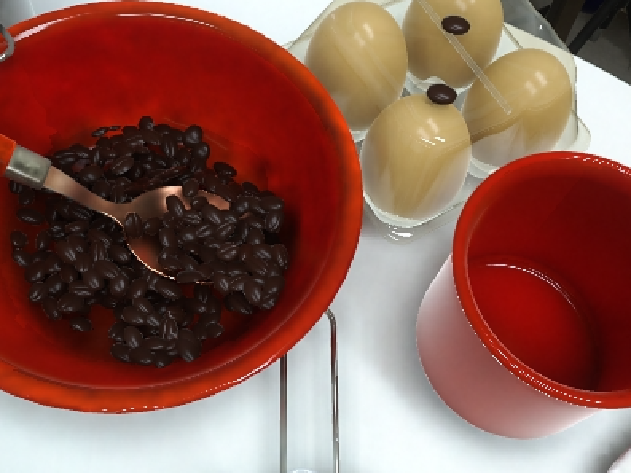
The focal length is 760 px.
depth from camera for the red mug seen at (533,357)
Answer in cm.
31.5 cm
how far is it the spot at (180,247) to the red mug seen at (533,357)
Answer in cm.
15.2 cm
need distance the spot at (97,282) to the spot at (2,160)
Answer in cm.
5.6 cm
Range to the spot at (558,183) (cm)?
27.3 cm
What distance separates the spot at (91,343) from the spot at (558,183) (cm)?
18.4 cm
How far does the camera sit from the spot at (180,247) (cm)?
30.9 cm
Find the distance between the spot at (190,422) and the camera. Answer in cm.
29.1 cm
